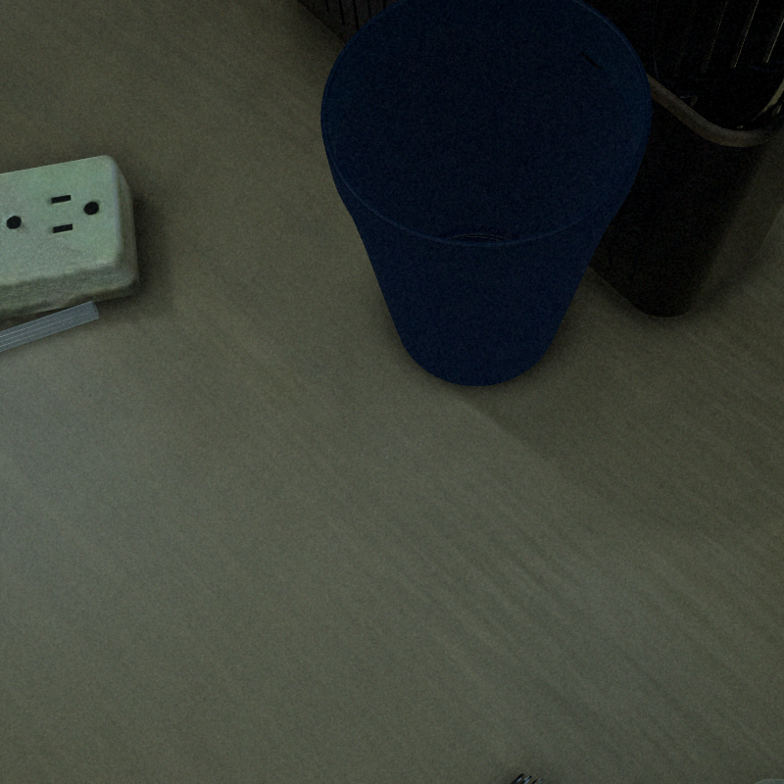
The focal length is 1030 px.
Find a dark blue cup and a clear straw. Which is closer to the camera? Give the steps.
Dark blue cup: at (416, 146), depth ≈ 33.1 cm
Clear straw: at (58, 319), depth ≈ 38.0 cm
Compare the depths: 33.1 < 38.0
Answer: dark blue cup
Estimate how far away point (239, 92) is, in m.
0.423
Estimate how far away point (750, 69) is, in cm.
31.3
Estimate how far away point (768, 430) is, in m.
0.351
